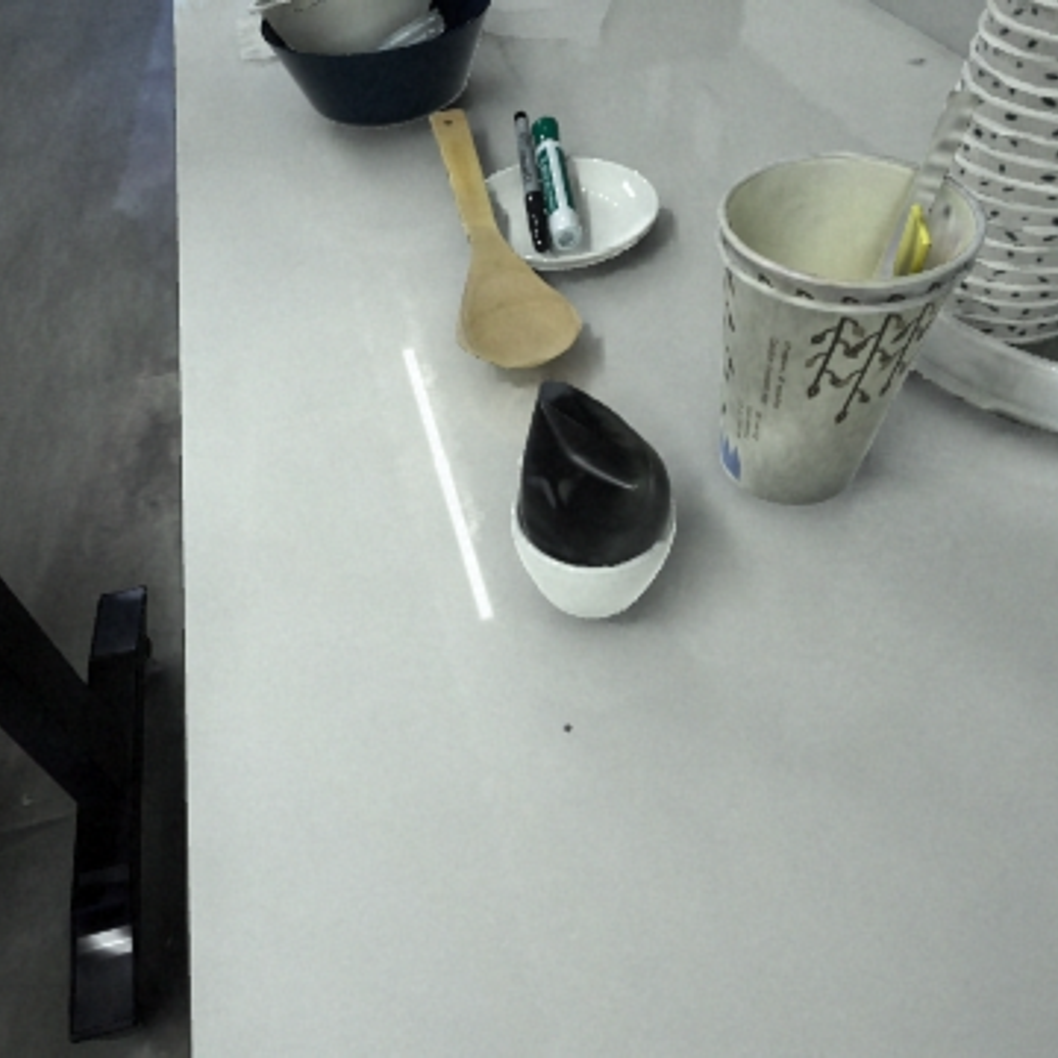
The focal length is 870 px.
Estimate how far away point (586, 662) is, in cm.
34.3
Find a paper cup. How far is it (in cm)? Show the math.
Location: (841, 345)
Edges: (723, 262), (910, 370)
Apparent size = √((910 − 723)² + (370 − 262)²) = 216 px
Physical size ≈ 8.2 cm
Distance = focal length × physical size / apparent size = 870 × 8.2 / 216 = 33.0 cm
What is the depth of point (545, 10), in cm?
79.8
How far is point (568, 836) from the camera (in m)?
0.30
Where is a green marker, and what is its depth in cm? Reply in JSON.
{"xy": [565, 210], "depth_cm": 51.6}
